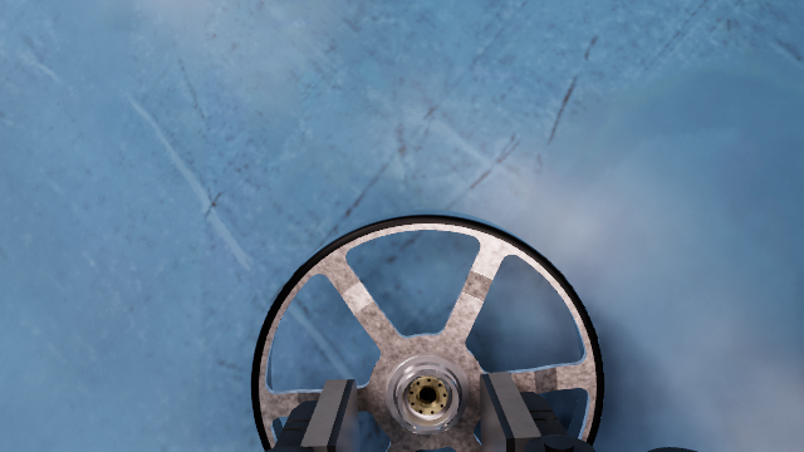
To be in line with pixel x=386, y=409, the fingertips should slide 0.008 meters left.
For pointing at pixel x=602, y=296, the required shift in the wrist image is up.
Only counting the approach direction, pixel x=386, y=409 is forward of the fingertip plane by 0.007 meters.
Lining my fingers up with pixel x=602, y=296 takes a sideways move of 0.051 meters right.
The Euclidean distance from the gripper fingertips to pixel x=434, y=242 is 0.058 meters.
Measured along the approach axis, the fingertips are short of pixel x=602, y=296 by 0.030 meters.
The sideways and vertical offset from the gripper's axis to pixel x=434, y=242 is 0.005 meters right and 0.036 meters up.
